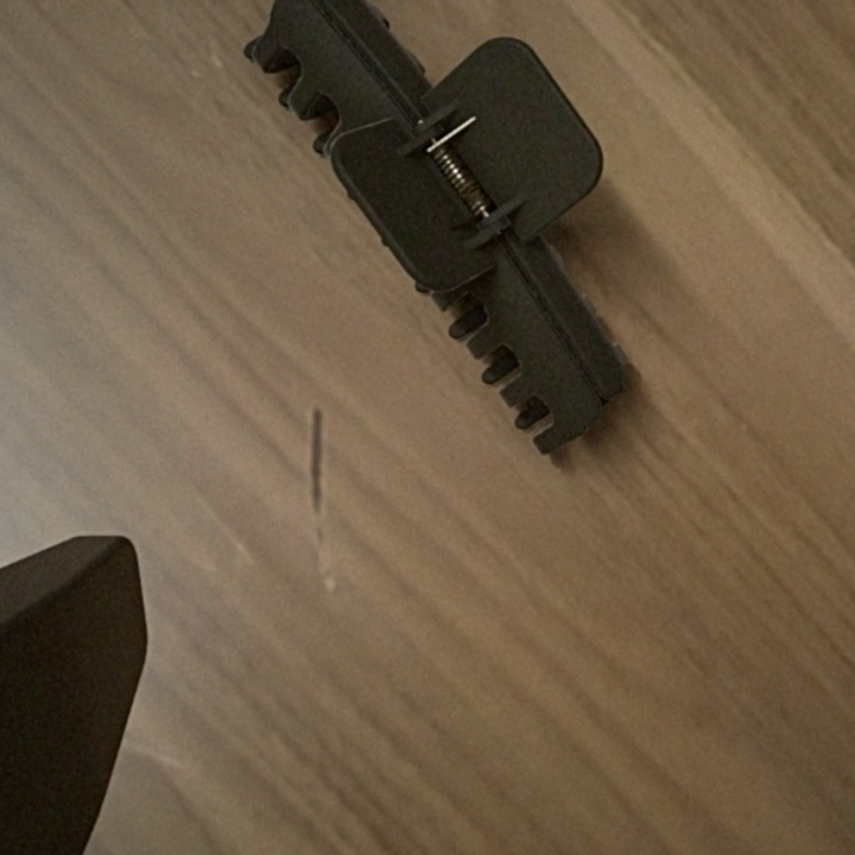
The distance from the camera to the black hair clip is 0.27 metres.
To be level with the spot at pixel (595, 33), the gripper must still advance 0.24 metres.
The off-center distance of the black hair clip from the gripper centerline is 0.03 metres to the left.
